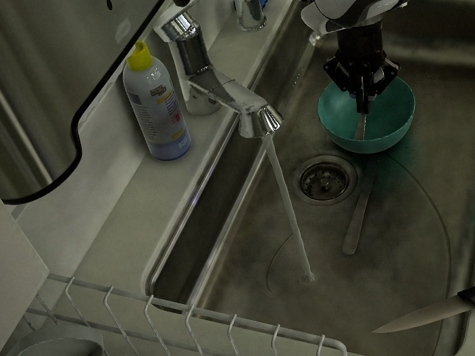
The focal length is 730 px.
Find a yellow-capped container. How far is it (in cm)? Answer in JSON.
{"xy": [151, 113], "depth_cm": 102.7}
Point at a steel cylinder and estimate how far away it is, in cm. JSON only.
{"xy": [257, 21], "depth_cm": 129.6}
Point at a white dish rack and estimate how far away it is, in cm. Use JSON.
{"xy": [185, 308], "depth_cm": 71.2}
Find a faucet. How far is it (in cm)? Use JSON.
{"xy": [263, 119], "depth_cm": 91.0}
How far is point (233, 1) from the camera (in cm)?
135.0
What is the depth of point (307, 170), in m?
1.27
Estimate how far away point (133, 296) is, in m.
0.73
